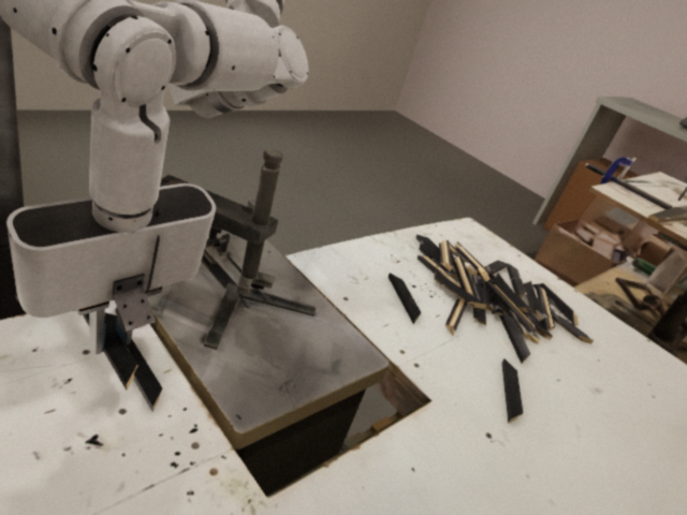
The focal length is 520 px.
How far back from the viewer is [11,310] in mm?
809

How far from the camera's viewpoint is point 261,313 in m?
0.735

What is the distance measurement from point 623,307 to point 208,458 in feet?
6.286

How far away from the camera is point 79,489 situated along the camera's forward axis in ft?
1.572

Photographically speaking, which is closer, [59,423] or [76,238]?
[76,238]

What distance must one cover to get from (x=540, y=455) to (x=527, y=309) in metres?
0.328

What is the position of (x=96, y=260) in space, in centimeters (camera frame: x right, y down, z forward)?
(-20.1, 0.2, 41.9)

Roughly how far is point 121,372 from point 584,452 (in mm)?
588

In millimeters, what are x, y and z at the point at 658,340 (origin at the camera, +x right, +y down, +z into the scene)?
(1014, 268, 1663)

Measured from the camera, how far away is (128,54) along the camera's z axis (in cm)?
31.9

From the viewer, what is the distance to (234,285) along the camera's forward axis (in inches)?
30.01

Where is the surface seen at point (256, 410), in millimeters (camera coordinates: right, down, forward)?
(-101, 176, 594)

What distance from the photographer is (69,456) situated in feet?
1.647

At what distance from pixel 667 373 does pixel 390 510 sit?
0.646 metres

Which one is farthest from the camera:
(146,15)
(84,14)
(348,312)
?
(348,312)

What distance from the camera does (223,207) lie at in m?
0.675

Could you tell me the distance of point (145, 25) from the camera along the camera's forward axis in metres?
0.323

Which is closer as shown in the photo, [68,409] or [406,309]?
[68,409]

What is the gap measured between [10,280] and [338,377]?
1.713ft

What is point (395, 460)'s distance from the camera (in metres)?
0.597

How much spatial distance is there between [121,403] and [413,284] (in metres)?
0.522

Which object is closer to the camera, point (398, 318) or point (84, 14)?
point (84, 14)

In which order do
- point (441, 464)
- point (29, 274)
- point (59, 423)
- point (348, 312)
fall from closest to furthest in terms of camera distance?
point (29, 274)
point (59, 423)
point (441, 464)
point (348, 312)
